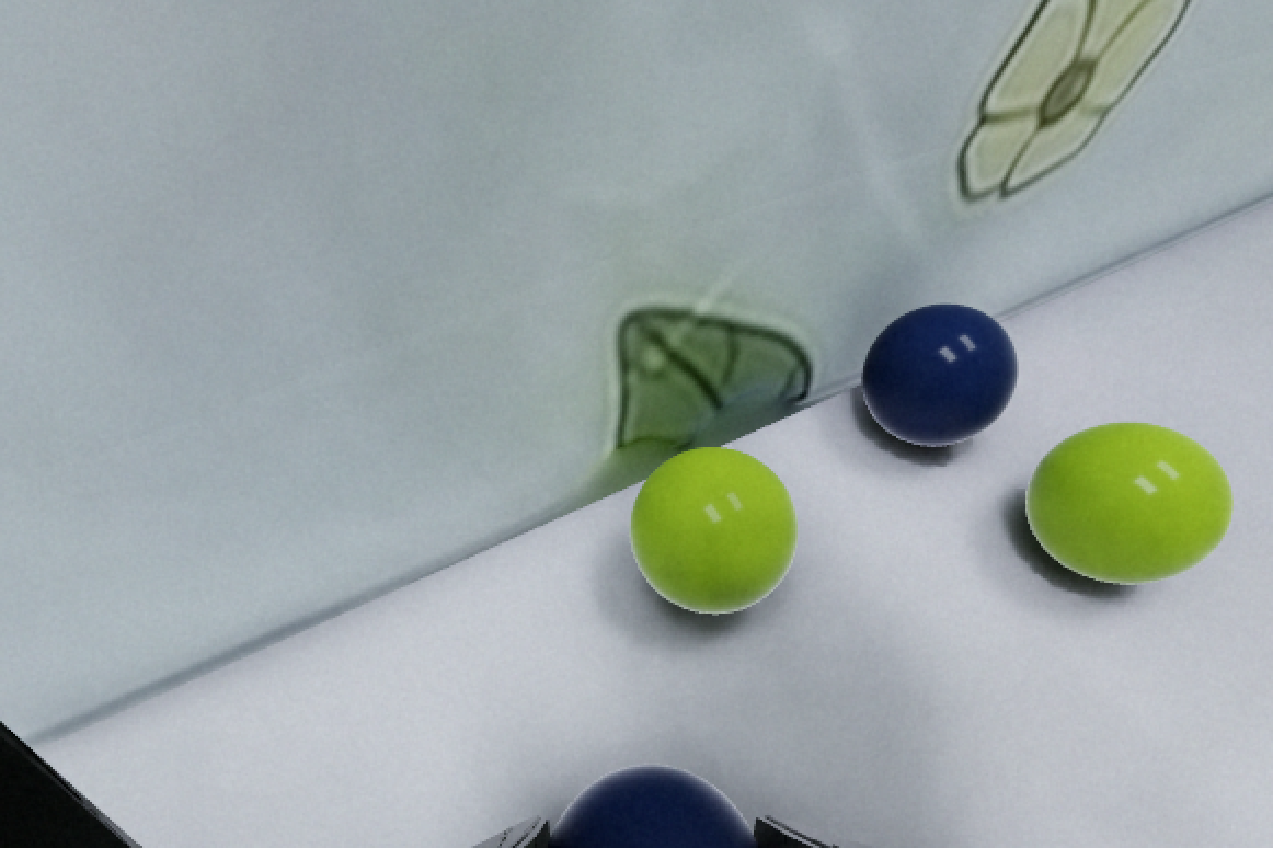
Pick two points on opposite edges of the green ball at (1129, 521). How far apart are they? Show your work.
Actual span: about 3.2 cm
Edge pixels: (1129, 422), (1129, 584)
Span in the image = 584 - 422 = 162 px
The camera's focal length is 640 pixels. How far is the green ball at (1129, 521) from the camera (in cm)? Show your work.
Depth = focal length * actual span / span in the image = 640 * 3.2 / 162 = 12.6 cm
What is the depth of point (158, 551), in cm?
10.4
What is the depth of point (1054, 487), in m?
0.13
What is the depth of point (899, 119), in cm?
12.2
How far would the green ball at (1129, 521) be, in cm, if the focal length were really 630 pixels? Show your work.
Depth = focal length * actual span / span in the image = 630 * 3.2 / 162 = 12.4 cm
